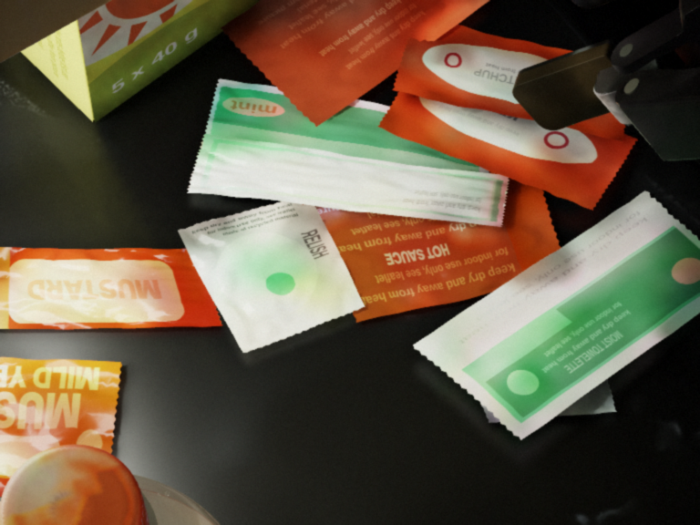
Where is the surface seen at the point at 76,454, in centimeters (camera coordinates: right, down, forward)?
(-5.5, 3.8, 49.7)

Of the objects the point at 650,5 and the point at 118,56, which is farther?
the point at 650,5

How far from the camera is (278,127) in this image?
0.78 meters

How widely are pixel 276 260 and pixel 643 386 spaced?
0.12m

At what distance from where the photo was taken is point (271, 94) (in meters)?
0.78

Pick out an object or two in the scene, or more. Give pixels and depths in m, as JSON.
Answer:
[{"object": "sachet", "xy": [54, 285], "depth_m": 0.753}]

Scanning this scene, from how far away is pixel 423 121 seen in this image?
775 millimetres

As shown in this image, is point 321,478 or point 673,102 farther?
point 321,478

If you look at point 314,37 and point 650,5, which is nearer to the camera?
point 314,37

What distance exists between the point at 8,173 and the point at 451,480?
17.1 centimetres

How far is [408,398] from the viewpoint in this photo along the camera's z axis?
740 millimetres

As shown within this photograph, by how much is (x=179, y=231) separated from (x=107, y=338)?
0.04 meters

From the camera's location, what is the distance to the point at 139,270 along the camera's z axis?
0.76 meters

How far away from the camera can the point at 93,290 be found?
75.2 cm

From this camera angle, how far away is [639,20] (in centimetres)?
107.4

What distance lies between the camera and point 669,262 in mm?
757

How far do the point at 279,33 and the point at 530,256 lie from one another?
0.11 m

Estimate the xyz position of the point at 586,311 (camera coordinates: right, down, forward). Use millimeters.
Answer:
(71, 15, 746)
